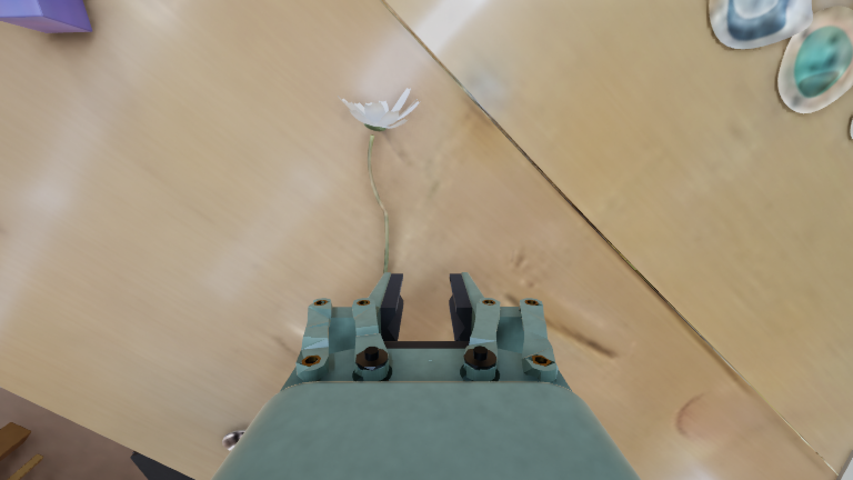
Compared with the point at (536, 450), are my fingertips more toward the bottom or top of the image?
Top
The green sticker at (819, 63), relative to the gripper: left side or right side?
Right
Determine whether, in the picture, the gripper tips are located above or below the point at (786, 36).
Below
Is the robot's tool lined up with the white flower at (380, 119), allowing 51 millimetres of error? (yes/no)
No
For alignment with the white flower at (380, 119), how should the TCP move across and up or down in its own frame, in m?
Left by 0.03 metres; up by 0.10 metres
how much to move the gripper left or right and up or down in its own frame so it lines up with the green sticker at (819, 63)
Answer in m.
Right by 0.27 metres; up by 0.15 metres
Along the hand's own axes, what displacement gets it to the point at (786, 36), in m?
Right by 0.24 metres; up by 0.16 metres; forward by 0.05 metres
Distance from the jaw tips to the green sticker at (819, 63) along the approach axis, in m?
0.05 metres
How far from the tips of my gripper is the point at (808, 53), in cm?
31 centimetres
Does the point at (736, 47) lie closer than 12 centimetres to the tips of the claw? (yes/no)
No
